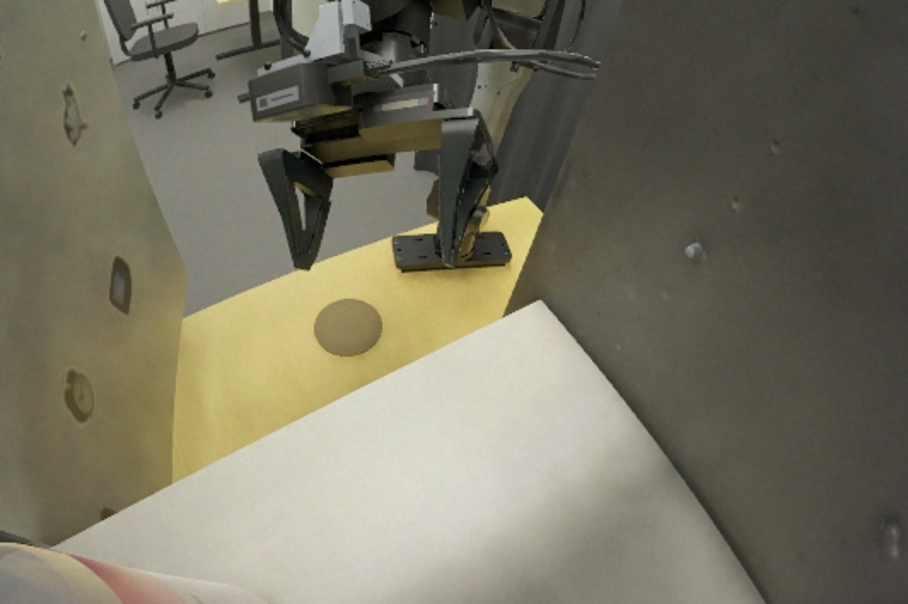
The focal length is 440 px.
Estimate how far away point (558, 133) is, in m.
1.233
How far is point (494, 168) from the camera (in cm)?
27.0
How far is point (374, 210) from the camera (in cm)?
184.0
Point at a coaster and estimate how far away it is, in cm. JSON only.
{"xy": [331, 328], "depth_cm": 63.5}
